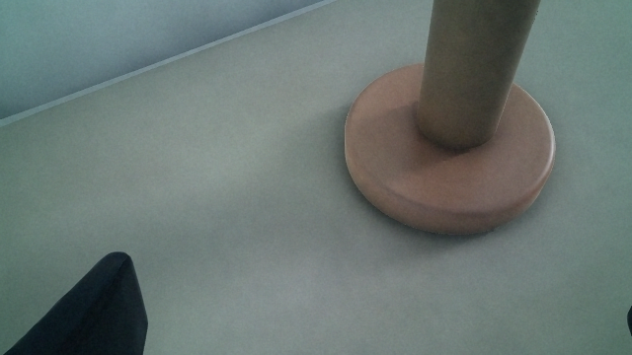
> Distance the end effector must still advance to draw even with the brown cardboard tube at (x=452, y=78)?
Roughly 17.2 centimetres.
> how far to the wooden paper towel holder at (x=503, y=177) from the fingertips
Roughly 20.8 centimetres.
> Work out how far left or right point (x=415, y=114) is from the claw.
4.8 centimetres to the right.
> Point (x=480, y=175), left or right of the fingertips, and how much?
8.0 centimetres to the right.
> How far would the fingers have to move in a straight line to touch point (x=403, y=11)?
Roughly 36.0 centimetres.
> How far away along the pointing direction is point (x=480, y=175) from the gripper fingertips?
Roughly 16.8 centimetres.
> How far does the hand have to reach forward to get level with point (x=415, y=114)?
Roughly 21.5 centimetres.
